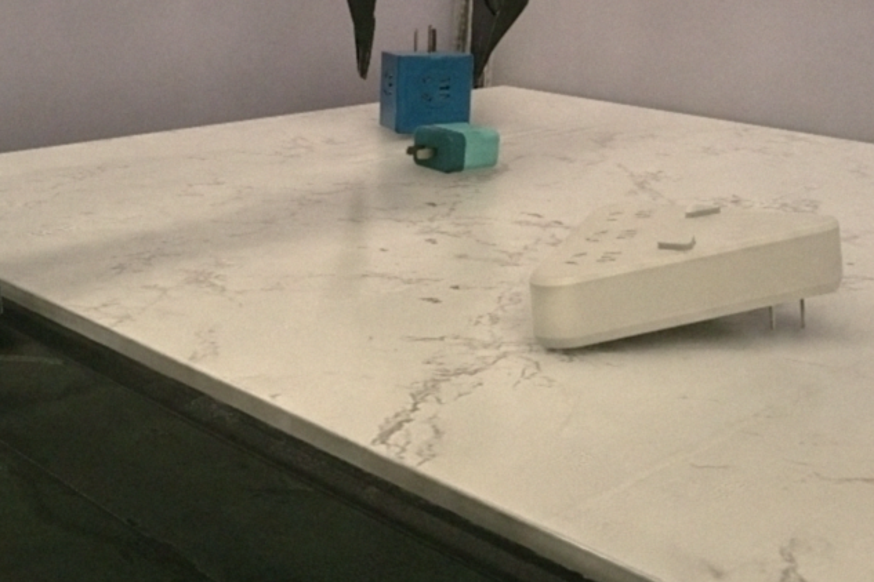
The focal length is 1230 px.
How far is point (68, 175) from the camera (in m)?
0.808
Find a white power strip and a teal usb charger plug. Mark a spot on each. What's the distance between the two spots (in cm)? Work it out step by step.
White power strip: at (644, 262), depth ~ 50.4 cm
Teal usb charger plug: at (457, 141), depth ~ 82.0 cm
Difference in the image plane ~ 12.1 cm
Depth difference = 82.0 - 50.4 = 31.6 cm
Straight-line distance = sqrt(difference in the image plane**2 + depth difference**2) = sqrt(12.1**2 + 31.6**2) = 33.8 cm
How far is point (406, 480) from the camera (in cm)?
41.3
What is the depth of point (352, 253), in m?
0.649
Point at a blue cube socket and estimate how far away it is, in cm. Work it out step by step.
Location: (419, 80)
Edge pixels: (381, 79), (471, 79)
Apparent size = 471 - 381 = 90 px
Actual size ~ 7.4 cm
Distance from the camera = focal length * actual size / apparent size = 1230 * 7.4 / 90 = 101.1 cm
